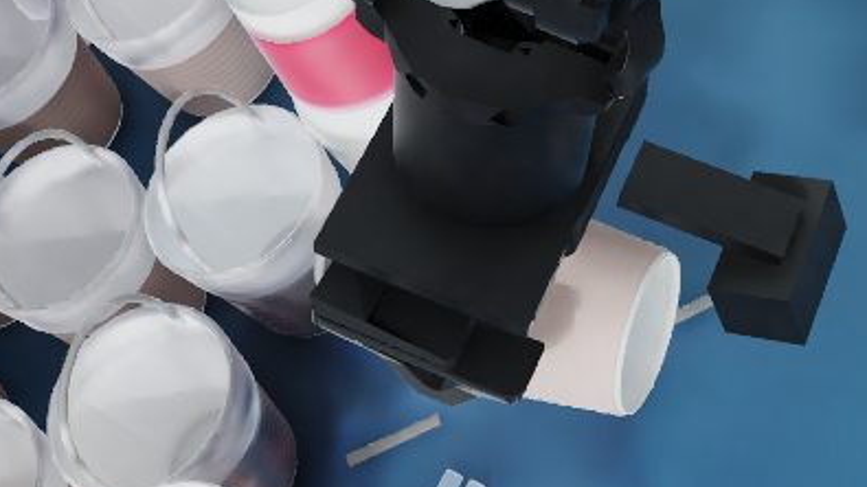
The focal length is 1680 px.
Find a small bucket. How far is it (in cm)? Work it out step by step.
Position in the image: (257, 194)
Endpoints: (230, 304), (253, 105)
Size in the image = sqrt((253 - 230)^2 + (304 - 105)^2) = 200 px
Physical size ≈ 7.6 cm
Depth = focal length * physical size / size in the image = 1680 * 7.6 / 200 = 63.8 cm
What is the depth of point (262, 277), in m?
0.61
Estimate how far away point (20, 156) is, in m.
0.74
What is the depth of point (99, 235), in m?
0.70
